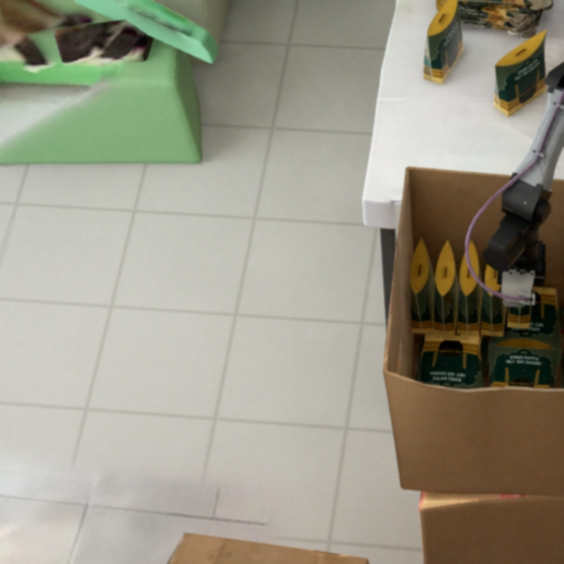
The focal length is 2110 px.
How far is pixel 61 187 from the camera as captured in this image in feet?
17.405

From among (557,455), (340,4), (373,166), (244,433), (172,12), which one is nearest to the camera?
(557,455)

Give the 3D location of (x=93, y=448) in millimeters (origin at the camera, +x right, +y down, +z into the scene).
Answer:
(-427, 379, 4793)

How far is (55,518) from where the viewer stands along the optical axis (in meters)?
4.682

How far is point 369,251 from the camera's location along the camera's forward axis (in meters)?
5.098

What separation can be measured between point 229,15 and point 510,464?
6.737 feet

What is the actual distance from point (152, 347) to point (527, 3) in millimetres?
1218

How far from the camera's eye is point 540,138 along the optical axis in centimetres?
386.3

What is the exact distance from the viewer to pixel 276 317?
4992 mm

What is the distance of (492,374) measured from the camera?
417.9cm

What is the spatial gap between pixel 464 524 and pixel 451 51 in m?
0.982

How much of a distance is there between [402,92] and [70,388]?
1.107 meters

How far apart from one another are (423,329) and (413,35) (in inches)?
26.46

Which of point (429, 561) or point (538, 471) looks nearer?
point (538, 471)

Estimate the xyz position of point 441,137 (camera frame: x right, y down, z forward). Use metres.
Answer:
(0.326, -0.293, 4.299)

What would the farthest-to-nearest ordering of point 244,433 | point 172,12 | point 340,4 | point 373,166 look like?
point 340,4, point 172,12, point 244,433, point 373,166

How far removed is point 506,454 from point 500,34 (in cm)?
99.0

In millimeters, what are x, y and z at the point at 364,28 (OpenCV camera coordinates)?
(218, -669, 5580)

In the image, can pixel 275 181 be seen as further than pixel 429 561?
Yes

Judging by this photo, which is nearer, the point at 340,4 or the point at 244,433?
the point at 244,433

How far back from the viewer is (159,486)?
4.715m

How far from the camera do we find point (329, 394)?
484.0cm

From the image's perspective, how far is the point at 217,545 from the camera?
14.199 feet
